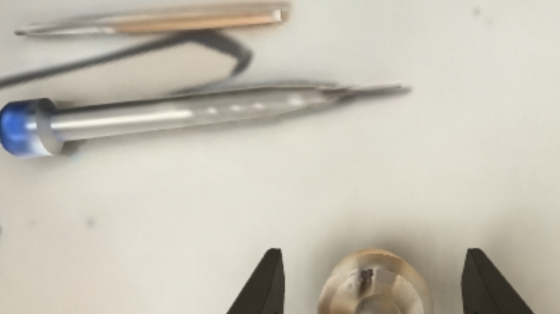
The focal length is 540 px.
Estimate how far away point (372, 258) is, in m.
0.13
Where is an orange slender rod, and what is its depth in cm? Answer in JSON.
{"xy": [222, 18], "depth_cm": 17.2}
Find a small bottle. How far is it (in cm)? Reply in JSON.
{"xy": [375, 269], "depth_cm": 12.6}
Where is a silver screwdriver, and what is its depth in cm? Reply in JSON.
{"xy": [17, 124], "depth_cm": 15.7}
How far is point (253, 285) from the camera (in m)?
0.12
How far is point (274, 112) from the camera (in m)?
0.17
